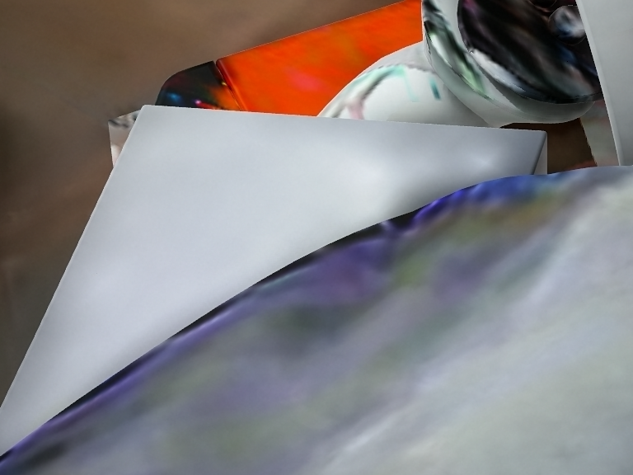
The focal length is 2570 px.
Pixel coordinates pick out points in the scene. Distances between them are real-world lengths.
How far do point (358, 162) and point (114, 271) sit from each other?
6.5 centimetres

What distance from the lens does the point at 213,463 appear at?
54.2 cm

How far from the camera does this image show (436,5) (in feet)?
2.178

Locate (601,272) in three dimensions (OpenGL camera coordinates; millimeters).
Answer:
(62, -8, -556)

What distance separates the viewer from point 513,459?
1.705 ft

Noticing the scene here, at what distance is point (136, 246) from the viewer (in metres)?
0.599

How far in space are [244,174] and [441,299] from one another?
0.233ft

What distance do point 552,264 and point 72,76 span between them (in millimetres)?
220

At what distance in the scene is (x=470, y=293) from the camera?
564mm

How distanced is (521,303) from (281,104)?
6.37 inches

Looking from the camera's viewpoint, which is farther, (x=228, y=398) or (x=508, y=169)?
(x=508, y=169)

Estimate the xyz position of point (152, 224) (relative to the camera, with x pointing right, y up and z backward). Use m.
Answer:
(-0.039, 0.003, -0.603)

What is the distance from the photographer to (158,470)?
54.1 centimetres

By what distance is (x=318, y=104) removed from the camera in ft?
2.297

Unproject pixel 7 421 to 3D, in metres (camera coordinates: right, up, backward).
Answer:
(-0.068, -0.041, -0.567)

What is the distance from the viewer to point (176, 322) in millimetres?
583

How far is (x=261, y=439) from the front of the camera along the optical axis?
545 millimetres

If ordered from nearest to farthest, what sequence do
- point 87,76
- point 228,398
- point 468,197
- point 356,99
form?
point 228,398 → point 468,197 → point 356,99 → point 87,76

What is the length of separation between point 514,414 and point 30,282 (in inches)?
7.81

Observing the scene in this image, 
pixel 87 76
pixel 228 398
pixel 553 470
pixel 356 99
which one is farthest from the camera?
pixel 87 76

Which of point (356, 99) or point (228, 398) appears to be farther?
point (356, 99)

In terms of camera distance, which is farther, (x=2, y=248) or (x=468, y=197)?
(x=2, y=248)

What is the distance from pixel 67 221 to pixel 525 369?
200 mm
